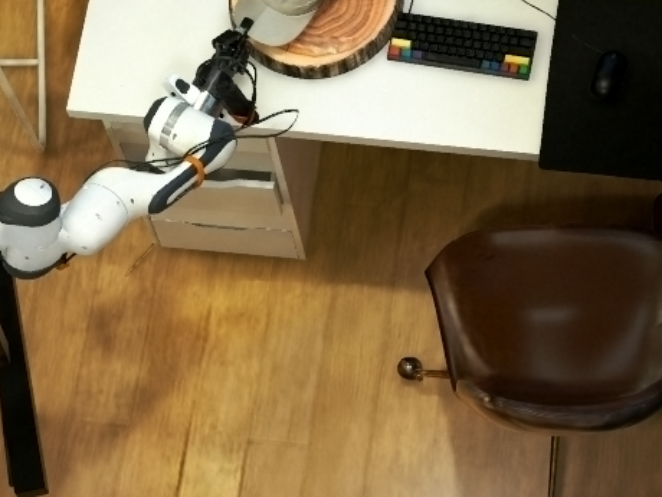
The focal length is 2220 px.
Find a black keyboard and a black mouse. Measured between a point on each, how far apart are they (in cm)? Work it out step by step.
Black keyboard: pixel (491, 58), depth ≈ 443.6 cm
Black mouse: pixel (610, 85), depth ≈ 436.3 cm
Offset in the image plane ≈ 23.3 cm
Depth offset = 443.6 − 436.3 = 7.3 cm
Distance = √(offset in the image plane² + depth offset²) = √(23.3² + 7.3²) = 24.4 cm
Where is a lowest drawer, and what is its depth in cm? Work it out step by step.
Pixel: (202, 234)
Edges: (157, 232), (294, 244)
Apparent span = √((294 − 157)² + (244 − 232)²) = 138 px
Physical span ≈ 32.1 cm
Depth = focal length × physical span ÷ apparent span = 2220 × 32.1 ÷ 138 = 516.4 cm
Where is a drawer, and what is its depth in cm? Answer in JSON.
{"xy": [236, 163], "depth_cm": 470.1}
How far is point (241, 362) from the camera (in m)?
5.083
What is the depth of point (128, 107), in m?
4.533
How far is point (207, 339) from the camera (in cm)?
511.6
